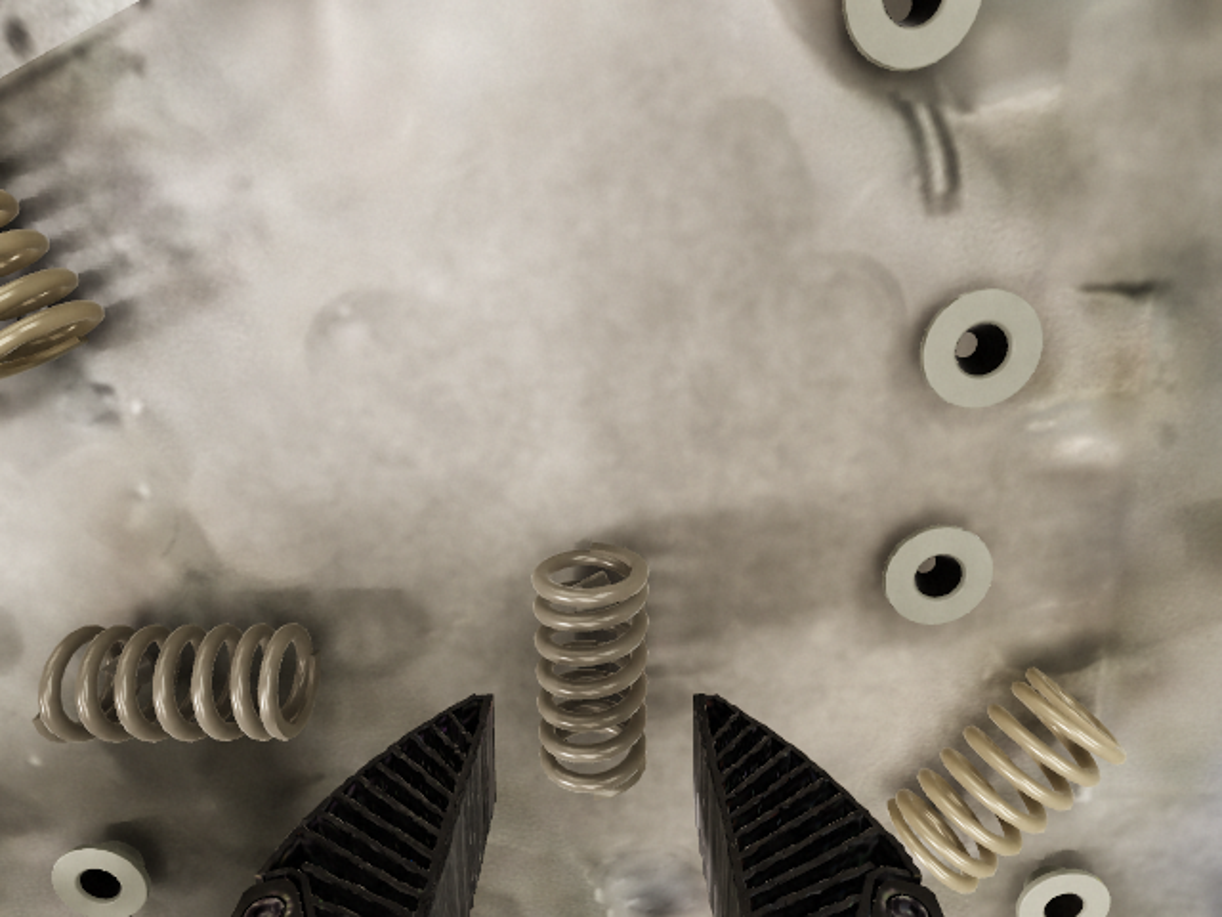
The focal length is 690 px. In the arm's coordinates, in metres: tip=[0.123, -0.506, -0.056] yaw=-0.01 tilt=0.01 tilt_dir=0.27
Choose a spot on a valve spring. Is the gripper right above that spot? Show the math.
Valve spring: pixel (579, 694)
Spot straight below the gripper: (595, 651)
Offset right in the image ≈ -0.003 m
Offset up in the image ≈ 0.003 m
Image right, in the arm's axes = (cos(yaw), sin(yaw)) = (cos(-0.01), sin(-0.01)) = (1.000, -0.010)
Image up, in the arm's axes = (-sin(yaw), cos(yaw)) = (0.010, 1.000)
Move = offset right × image right + offset up × image up = -0.003 × (1.000, -0.010) + 0.003 × (0.010, 1.000) = (-0.003, 0.003) m
Goal = tip + move = (0.123, -0.506) + (-0.003, 0.003) = (0.120, -0.503) m
Distance to move = √((-0.003)² + 0.003²) = 0.004 m
Lined up (within 0.02 m)? 0.004 < 0.02, so yes
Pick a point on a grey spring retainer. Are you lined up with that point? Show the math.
Grey spring retainer: pixel (951, 579)
Spot straight below the gripper: (595, 651)
Offset right in the image ≈ 0.085 m
Offset up in the image ≈ 0.020 m
Image right, in the arm's axes = (cos(yaw), sin(yaw)) = (cos(-0.01), sin(-0.01)) = (1.000, -0.010)
Image up, in the arm's axes = (-sin(yaw), cos(yaw)) = (0.010, 1.000)
Move = offset right × image right + offset up × image up = 0.085 × (1.000, -0.010) + 0.020 × (0.010, 1.000) = (0.085, 0.019) m
Goal = tip + move = (0.123, -0.506) + (0.085, 0.019) = (0.208, -0.487) m
Distance to move = √(0.085² + 0.019²) = 0.087 m
Lined up (within 0.02 m)? 0.087 ≥ 0.02, so no
